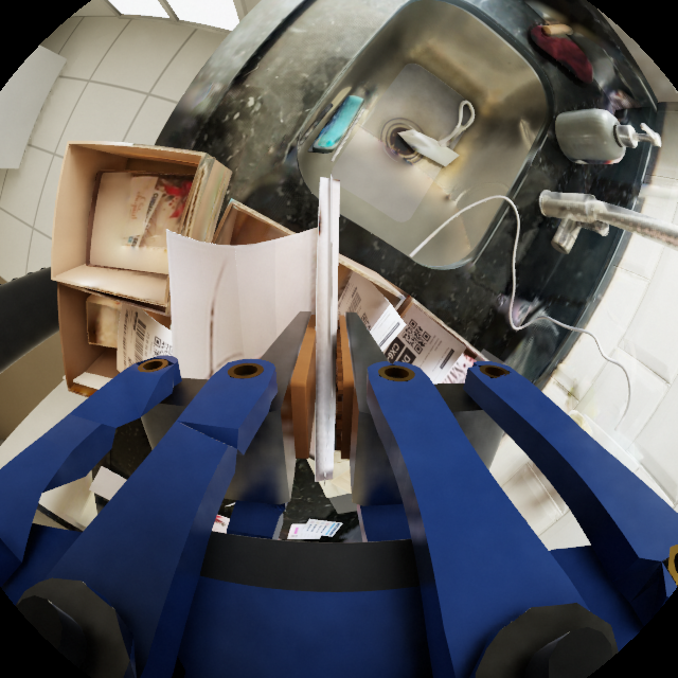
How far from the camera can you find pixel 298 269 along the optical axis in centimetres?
11.7

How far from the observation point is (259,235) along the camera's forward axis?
1.031 ft

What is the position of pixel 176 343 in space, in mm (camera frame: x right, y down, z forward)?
(-93, 3, 148)

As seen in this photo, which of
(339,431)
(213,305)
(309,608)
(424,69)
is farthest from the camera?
(424,69)

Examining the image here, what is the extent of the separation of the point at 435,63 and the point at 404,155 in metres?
0.233

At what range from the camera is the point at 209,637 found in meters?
0.011

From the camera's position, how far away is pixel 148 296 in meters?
0.214

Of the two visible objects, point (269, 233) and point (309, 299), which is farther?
point (269, 233)

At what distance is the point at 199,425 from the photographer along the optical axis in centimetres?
3.0

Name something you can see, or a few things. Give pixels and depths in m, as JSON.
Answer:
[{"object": "tap", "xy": [566, 235], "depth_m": 0.297}, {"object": "cardboard box", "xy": [69, 265], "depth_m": 0.197}, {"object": "grey soap dispenser", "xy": [573, 134], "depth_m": 0.243}, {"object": "turquoise sponge", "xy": [335, 134], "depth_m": 0.323}]

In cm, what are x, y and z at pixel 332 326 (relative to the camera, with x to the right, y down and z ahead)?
(-0.2, -0.4, 8.7)

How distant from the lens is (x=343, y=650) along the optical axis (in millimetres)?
12

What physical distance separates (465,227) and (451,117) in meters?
0.250

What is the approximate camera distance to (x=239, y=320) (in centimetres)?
13.7

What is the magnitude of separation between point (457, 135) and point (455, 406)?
59.4 centimetres

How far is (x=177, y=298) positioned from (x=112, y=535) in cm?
15.1

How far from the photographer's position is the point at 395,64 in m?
0.362

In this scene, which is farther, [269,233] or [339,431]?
[269,233]
